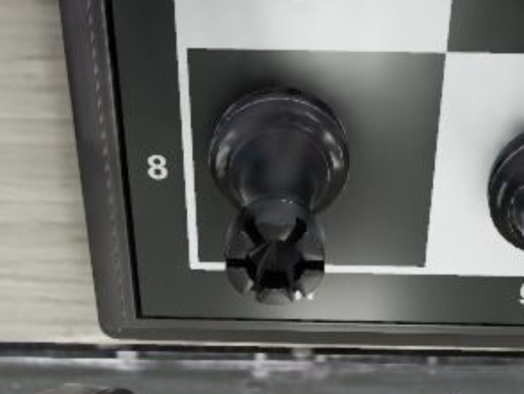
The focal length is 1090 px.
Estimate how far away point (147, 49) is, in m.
0.133
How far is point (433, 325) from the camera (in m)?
0.157
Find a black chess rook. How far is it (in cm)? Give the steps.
Position in the image: (305, 157)
Opposite edges: (228, 203), (345, 185)
Size in pixels = √((345 − 228)² + (203 − 185)²) = 118 px
Actual size ≈ 1.5 cm
Depth = focal length × actual size ÷ size in pixels = 1090 × 1.5 ÷ 118 = 13.9 cm
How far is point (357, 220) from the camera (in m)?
0.147
